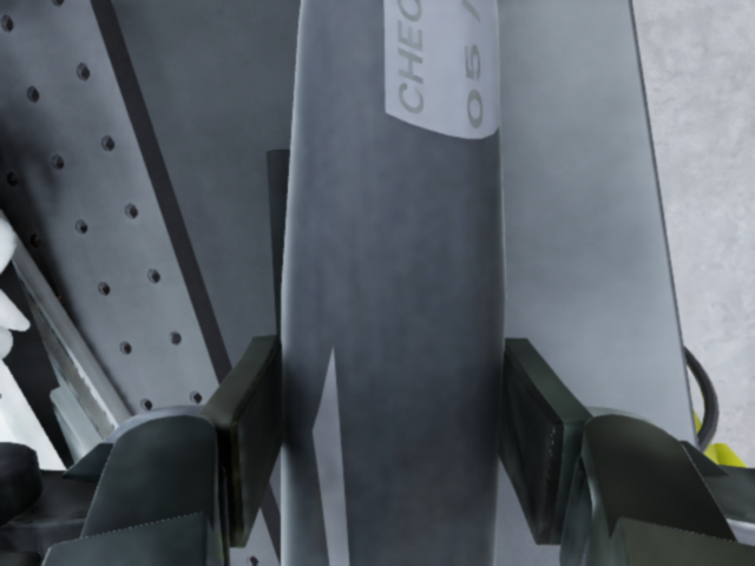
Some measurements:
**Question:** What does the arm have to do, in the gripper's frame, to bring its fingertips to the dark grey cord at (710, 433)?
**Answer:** Right: 14.4 cm, down: 6.9 cm and forward: 9.6 cm

